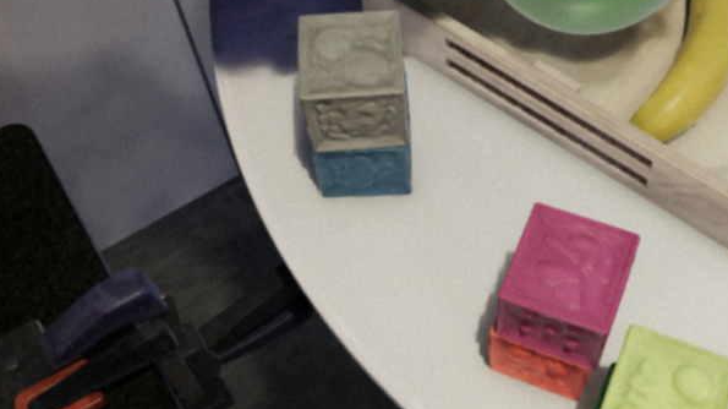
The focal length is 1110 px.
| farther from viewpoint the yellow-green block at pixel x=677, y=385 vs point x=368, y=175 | Point x=368, y=175 |
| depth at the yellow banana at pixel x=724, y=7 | 65.7 centimetres |
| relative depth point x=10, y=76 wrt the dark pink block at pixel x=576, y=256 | 95.2 centimetres |
